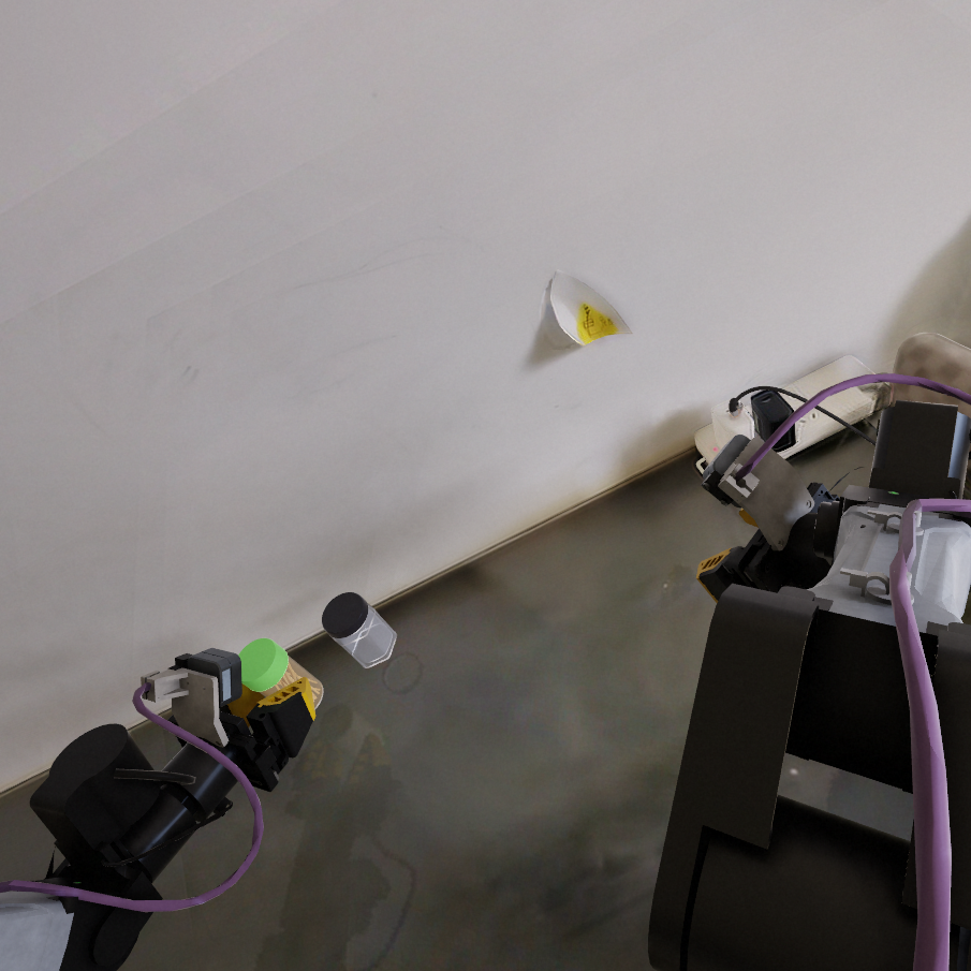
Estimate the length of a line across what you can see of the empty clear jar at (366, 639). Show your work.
Physical span ≈ 4.9 cm
Edges: (350, 654), (386, 622)
Apparent span = √((386 − 350)² + (654 − 622)²) = 48 px
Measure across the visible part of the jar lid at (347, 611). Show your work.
Physical span ≈ 4.9 cm
Edges: (327, 632), (362, 597)
Apparent span = √((362 − 327)² + (632 − 597)²) = 49 px
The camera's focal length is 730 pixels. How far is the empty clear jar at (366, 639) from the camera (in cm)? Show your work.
Distance = focal length × physical span ÷ apparent span = 730 × 4.9 ÷ 48 = 74.5 cm
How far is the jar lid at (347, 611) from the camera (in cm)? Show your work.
Distance = focal length × physical span ÷ apparent span = 730 × 4.9 ÷ 49 = 73.0 cm
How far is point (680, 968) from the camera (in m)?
0.219
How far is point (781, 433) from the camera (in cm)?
49.4
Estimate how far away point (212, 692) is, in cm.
61.6
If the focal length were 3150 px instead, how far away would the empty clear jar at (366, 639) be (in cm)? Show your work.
Distance = focal length × physical span ÷ apparent span = 3150 × 4.9 ÷ 48 = 321.6 cm
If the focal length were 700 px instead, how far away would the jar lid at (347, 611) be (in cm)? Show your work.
Distance = focal length × physical span ÷ apparent span = 700 × 4.9 ÷ 49 = 70.0 cm
